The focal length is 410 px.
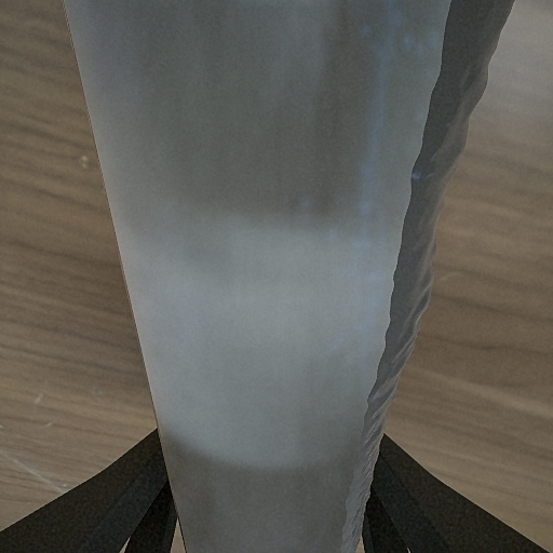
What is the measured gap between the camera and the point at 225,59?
0.103 ft

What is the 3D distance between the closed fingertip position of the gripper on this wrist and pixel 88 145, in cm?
9.5

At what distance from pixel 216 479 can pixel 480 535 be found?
39mm

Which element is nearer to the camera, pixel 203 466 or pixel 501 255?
pixel 203 466

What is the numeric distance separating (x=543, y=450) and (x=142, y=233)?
0.607 ft

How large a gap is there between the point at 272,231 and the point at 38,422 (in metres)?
0.188

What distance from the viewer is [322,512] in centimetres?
7.1

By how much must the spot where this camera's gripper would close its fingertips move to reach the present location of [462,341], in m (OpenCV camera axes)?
(0.065, -0.020, 0.029)

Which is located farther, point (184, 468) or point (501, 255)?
point (501, 255)

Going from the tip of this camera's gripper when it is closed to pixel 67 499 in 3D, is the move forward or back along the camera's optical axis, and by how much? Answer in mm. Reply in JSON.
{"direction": "back", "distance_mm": 46}

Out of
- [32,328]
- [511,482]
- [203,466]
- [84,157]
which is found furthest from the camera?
[511,482]

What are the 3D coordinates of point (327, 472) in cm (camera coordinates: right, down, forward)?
(0.8, 3.1, 6.4)

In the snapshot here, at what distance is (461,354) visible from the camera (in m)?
0.143

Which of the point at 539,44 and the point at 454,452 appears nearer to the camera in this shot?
the point at 539,44

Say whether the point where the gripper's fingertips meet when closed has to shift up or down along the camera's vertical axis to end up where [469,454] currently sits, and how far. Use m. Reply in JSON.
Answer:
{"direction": "down", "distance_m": 0.030}

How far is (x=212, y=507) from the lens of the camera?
70 mm

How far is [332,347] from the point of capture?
0.049 m

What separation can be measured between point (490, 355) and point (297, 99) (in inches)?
5.41

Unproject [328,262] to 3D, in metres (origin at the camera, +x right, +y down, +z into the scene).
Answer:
(0.005, -0.001, 0.042)

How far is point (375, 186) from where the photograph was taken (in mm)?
39

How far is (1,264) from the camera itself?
13.9 centimetres

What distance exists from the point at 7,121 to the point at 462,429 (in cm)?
18.7

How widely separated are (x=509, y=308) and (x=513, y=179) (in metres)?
0.043

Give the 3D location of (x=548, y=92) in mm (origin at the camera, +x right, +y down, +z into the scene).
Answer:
(67, -45, 100)

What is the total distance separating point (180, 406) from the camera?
0.058 metres

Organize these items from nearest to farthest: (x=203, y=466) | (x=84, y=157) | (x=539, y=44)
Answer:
(x=203, y=466), (x=539, y=44), (x=84, y=157)

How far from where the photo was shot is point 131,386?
16.4 cm
